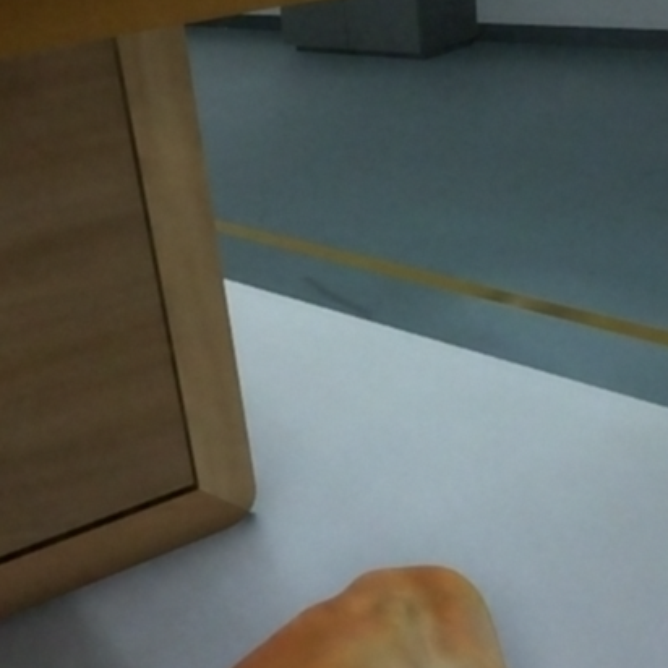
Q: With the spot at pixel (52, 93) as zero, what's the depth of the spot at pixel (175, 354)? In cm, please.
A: 3.3
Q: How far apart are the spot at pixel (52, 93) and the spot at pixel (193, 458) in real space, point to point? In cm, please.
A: 9.7
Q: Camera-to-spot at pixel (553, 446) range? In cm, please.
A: 28.7
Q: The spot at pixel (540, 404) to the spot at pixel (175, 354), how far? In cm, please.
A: 12.1
